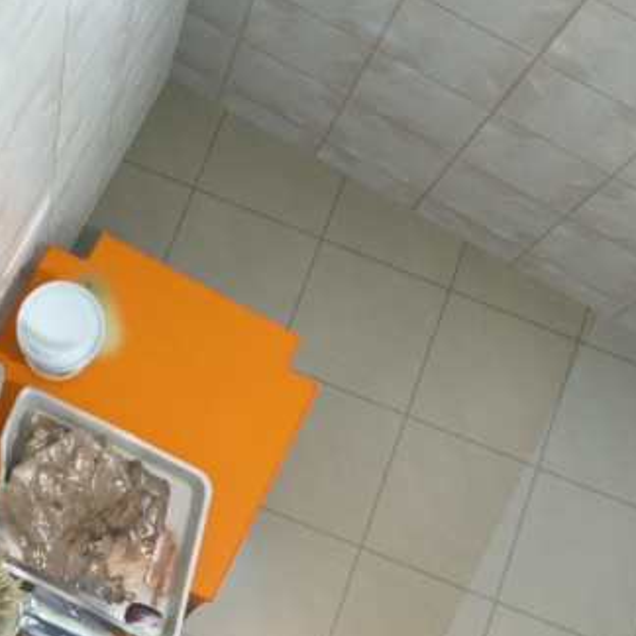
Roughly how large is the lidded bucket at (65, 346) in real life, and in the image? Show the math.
Real size ≈ 19.4 cm
Edge pixels: (40, 286), (81, 368)
Apparent size = √((81 - 40)² + (368 - 286)²) = 92 px
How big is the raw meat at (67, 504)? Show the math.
Real size ≈ 34.2 cm
Edge pixels: (9, 481), (156, 540)
Apparent size = √((156 - 9)² + (540 - 481)²) = 158 px
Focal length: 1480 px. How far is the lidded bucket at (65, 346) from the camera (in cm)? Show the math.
Depth = focal length · real size / apparent size = 1480 · 19.4 / 92 = 312.1 cm
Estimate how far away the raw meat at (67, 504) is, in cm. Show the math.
Depth = focal length · real size / apparent size = 1480 · 34.2 / 158 = 320.4 cm
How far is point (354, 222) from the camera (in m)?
4.12
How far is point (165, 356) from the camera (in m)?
3.24
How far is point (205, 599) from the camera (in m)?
3.11
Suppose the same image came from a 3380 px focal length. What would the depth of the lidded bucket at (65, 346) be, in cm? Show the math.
Depth = focal length · real size / apparent size = 3380 · 19.4 / 92 = 712.7 cm
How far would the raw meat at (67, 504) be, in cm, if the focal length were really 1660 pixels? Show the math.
Depth = focal length · real size / apparent size = 1660 · 34.2 / 158 = 359.3 cm
